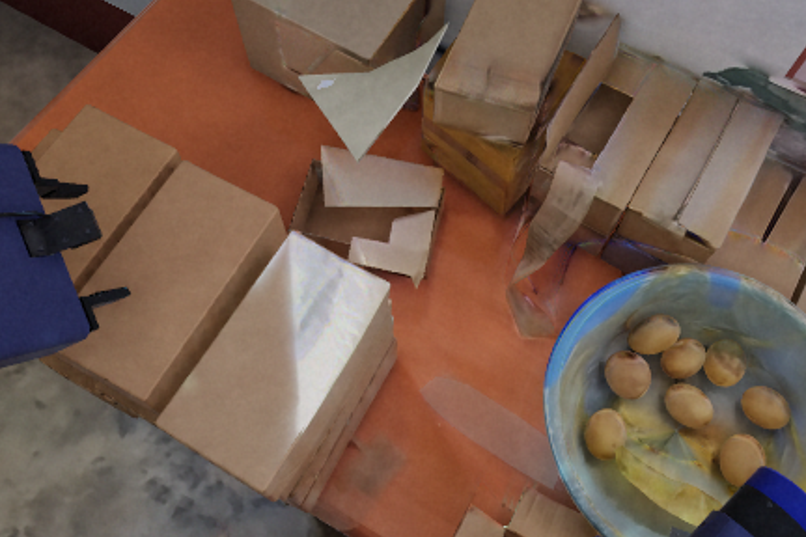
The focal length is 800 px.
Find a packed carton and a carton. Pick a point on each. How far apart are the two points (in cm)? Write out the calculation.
Packed carton: pixel (331, 314), depth: about 69.9 cm
Carton: pixel (609, 127), depth: about 103.9 cm
Gap in the image plane: about 37.6 cm
Depth gap = 103.9 - 69.9 = 34.0 cm
Straight-line distance = sqrt(gap in the image plane^2 + depth gap^2) = sqrt(37.6^2 + 34.0^2) = 50.7 cm
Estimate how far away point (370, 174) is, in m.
1.004
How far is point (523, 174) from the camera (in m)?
1.013
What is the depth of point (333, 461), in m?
0.886
